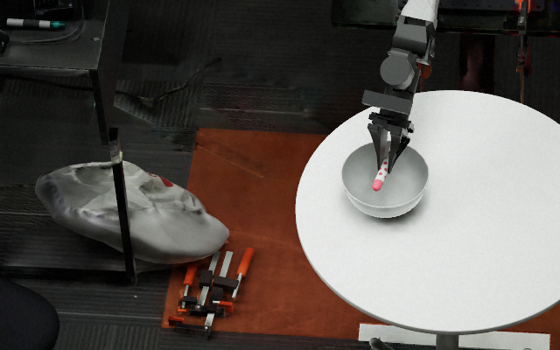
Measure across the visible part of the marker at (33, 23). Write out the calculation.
True span ≈ 12.7 cm
Opposite edges: (7, 22), (66, 25)
Span in the image = √((66 - 7)² + (25 - 22)²) = 59 px
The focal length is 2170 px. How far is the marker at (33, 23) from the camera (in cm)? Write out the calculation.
Depth = focal length · true span / span in the image = 2170 · 12.7 / 59 = 467.1 cm
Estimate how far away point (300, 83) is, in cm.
542.7
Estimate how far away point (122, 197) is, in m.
4.796
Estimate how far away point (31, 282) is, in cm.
506.5
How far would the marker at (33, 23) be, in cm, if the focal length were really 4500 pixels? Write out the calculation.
Depth = focal length · true span / span in the image = 4500 · 12.7 / 59 = 968.6 cm
